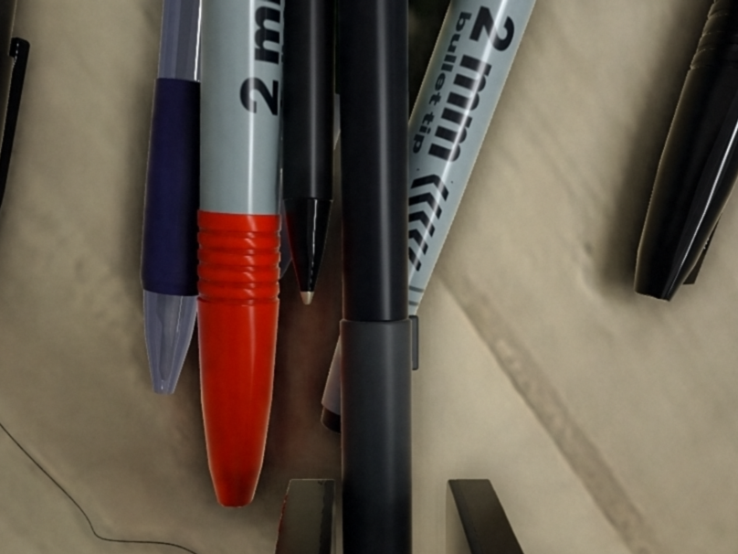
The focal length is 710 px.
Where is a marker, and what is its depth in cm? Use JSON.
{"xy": [256, 93], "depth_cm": 10.3}
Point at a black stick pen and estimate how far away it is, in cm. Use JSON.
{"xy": [313, 175], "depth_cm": 10.6}
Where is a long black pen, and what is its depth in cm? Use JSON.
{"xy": [366, 93], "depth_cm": 10.0}
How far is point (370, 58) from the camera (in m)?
0.100
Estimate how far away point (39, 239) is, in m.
0.125
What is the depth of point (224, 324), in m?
0.111
